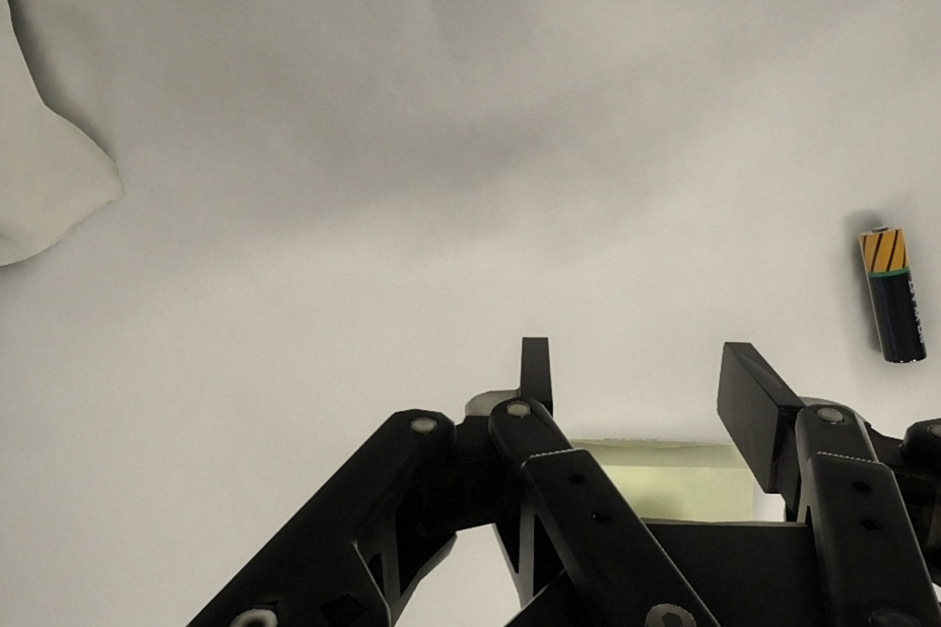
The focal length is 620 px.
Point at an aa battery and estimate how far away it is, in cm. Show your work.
Location: (894, 331)
Endpoints: (879, 227), (906, 363)
Size in the image = √((906 - 879)² + (363 - 227)²) = 139 px
Actual size ≈ 5.1 cm
Depth = focal length · actual size / size in the image = 620 · 5.1 / 139 = 22.7 cm
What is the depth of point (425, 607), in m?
0.251
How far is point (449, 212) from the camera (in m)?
0.240
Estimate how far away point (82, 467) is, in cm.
25.0
